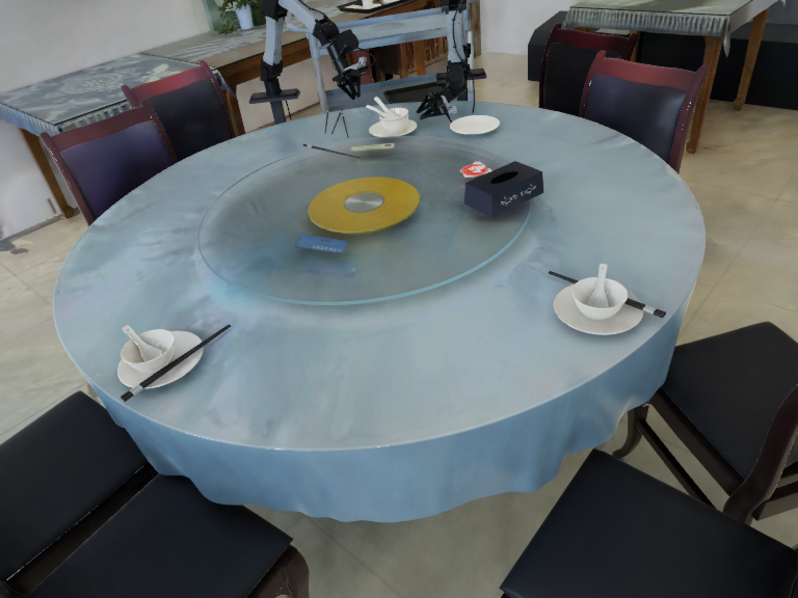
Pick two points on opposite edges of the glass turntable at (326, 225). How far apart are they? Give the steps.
Real size ~ 77.1 cm
Endpoints: (195, 244), (467, 205)
Size in the image = sqrt((467 - 195)**2 + (244 - 205)**2) = 275 px
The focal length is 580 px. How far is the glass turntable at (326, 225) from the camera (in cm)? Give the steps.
Distance = focal length * real size / size in the image = 580 * 77.1 / 275 = 162.6 cm
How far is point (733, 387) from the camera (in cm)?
143.9
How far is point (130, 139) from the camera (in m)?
2.393
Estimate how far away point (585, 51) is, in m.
2.612
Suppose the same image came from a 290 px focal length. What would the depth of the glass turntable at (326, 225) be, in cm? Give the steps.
Distance = focal length * real size / size in the image = 290 * 77.1 / 275 = 81.3 cm
